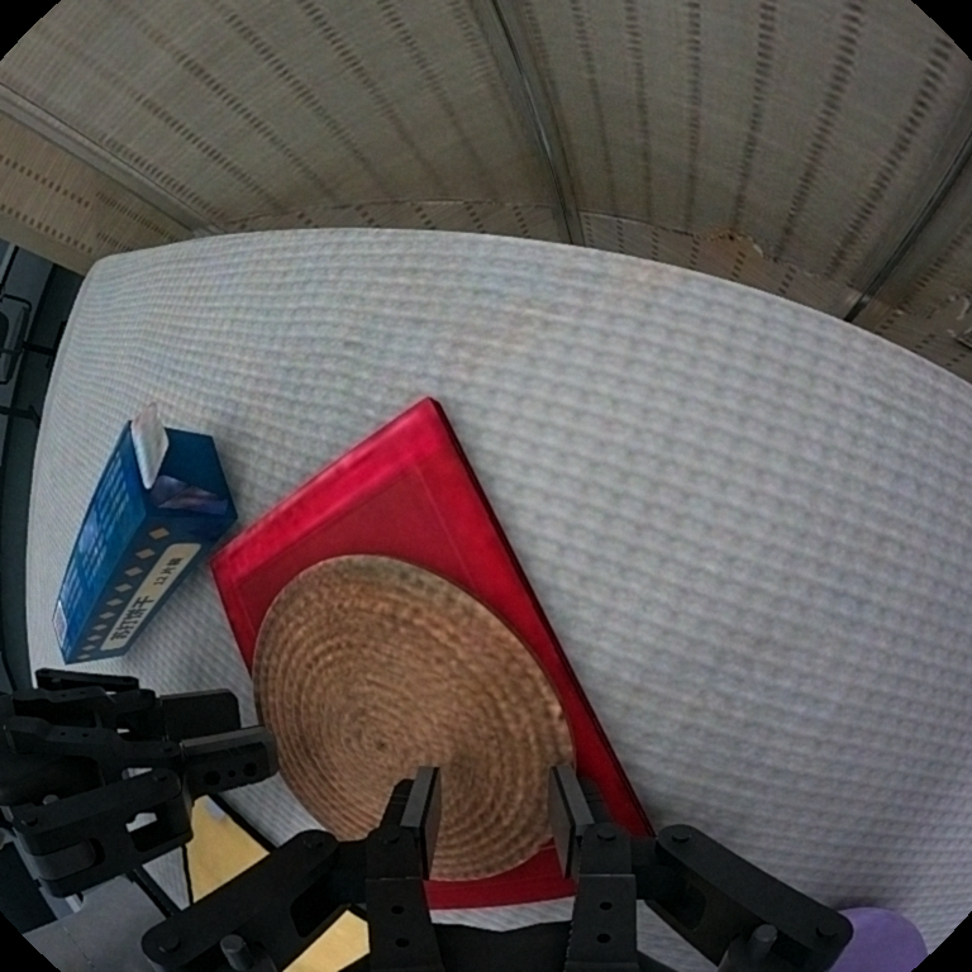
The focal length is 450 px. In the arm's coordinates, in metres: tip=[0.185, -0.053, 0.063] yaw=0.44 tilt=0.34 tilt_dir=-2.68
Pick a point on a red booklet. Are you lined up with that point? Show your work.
Red booklet: pixel (339, 513)
Going straight down, the gripper lands at: (512, 769)
Error right in the image ≈ -0.076 m
Error up in the image ≈ 0.095 m
Image right, in the arm's axes = (cos(yaw), sin(yaw)) = (cos(0.44), sin(0.44)) = (0.905, 0.426)
Image up, in the arm's axes = (-sin(yaw), cos(yaw)) = (-0.426, 0.905)
Move = error right · image right + error up · image up = -0.076 · (0.905, 0.426) + 0.095 · (-0.426, 0.905) = (-0.109, 0.054) m
Goal = tip + move = (0.185, -0.053) + (-0.109, 0.054) = (0.076, 0.001) m
Length of the move = √((-0.109)² + 0.054²) = 0.122 m
Lined up (within 0.02 m)? 0.122 ≥ 0.02, so no
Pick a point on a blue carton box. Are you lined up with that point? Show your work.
Blue carton box: pixel (174, 489)
Going straight down, the gripper lands at: (512, 769)
Error right in the image ≈ -0.147 m
Error up in the image ≈ 0.105 m
Image right, in the arm's axes = (cos(yaw), sin(yaw)) = (cos(0.44), sin(0.44)) = (0.905, 0.426)
Image up, in the arm's axes = (-sin(yaw), cos(yaw)) = (-0.426, 0.905)
Move = error right · image right + error up · image up = -0.147 · (0.905, 0.426) + 0.105 · (-0.426, 0.905) = (-0.178, 0.032) m
Goal = tip + move = (0.185, -0.053) + (-0.178, 0.032) = (0.007, -0.021) m
Length of the move = √((-0.178)² + 0.032²) = 0.181 m
Lined up (within 0.02 m)? 0.181 ≥ 0.02, so no
